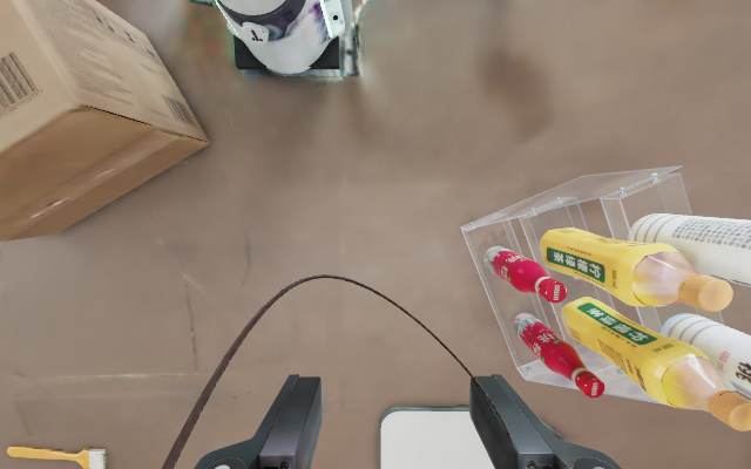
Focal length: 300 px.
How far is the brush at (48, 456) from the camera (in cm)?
62.5
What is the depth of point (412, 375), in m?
0.585
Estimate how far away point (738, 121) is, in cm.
51.2
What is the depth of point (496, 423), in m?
0.103
